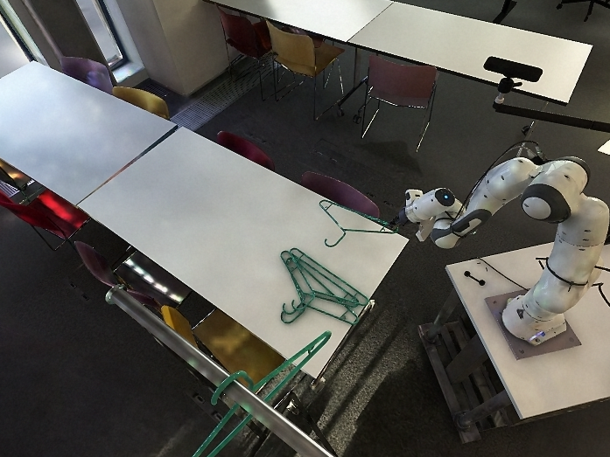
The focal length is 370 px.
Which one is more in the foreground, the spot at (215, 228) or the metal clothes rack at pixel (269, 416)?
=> metal clothes rack at pixel (269, 416)
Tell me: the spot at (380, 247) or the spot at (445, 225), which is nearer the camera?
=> spot at (445, 225)
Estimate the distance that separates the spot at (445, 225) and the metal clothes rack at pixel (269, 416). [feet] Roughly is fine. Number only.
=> 3
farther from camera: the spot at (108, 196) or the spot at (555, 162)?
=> spot at (108, 196)
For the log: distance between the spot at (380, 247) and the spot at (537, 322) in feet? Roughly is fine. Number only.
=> 2
